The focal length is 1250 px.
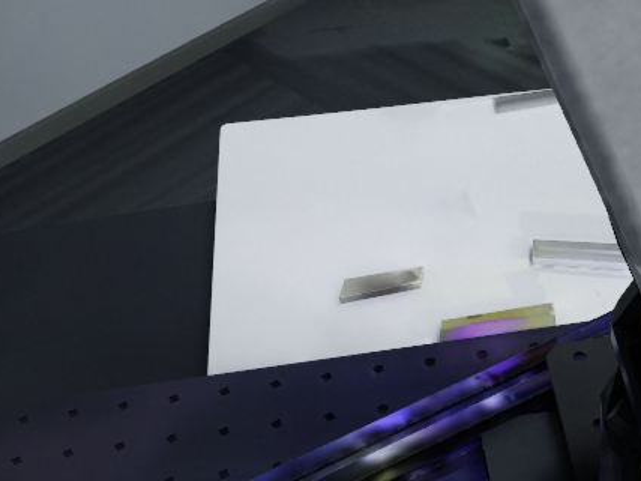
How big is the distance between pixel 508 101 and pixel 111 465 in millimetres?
338

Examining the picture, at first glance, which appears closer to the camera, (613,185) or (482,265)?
(613,185)

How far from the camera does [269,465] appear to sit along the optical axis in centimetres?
57.4

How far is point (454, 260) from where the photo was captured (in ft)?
2.190

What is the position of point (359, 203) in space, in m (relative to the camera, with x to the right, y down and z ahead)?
(0.022, -0.021, 0.715)

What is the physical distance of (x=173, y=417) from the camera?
60.5cm

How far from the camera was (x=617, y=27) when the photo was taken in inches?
12.59

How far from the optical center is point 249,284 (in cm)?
67.8

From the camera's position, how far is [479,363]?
1.969 feet

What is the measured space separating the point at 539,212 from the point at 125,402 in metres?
0.247

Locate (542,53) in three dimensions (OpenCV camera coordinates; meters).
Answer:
(0.060, -0.051, 0.338)

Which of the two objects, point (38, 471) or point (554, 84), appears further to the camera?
point (38, 471)

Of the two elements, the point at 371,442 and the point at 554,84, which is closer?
the point at 554,84

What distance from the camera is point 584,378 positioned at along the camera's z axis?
54.8cm

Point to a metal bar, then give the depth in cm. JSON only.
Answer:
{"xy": [499, 319], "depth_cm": 62.4}

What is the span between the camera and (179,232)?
28.68 inches

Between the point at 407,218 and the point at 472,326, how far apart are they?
9.8 centimetres

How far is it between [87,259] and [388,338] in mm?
196
